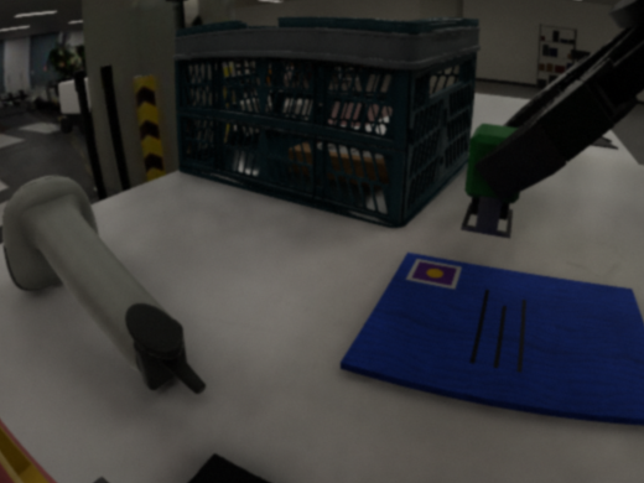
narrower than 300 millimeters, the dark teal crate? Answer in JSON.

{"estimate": true}

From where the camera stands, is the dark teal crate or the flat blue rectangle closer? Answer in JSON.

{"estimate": "flat blue rectangle"}

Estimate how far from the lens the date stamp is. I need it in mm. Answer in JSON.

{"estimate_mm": 224}

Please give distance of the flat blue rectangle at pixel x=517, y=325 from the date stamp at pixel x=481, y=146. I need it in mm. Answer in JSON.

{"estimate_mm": 104}

